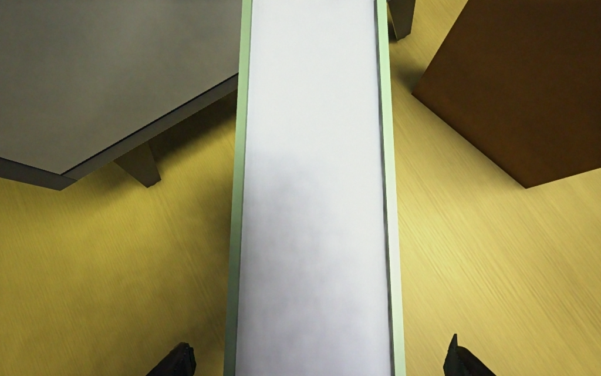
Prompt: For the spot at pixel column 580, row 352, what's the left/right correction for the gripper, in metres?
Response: 0.266 m to the right

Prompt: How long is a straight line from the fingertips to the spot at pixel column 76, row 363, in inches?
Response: around 14.3 in

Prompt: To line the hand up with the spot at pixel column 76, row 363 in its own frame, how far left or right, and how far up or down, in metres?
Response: 0.250 m to the left; 0.222 m down

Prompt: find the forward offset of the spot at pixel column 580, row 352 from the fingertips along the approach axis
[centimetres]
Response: around 15.7 cm

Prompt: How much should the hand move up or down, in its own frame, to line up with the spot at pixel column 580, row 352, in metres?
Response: 0.192 m down

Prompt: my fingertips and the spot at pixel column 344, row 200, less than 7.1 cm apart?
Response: yes

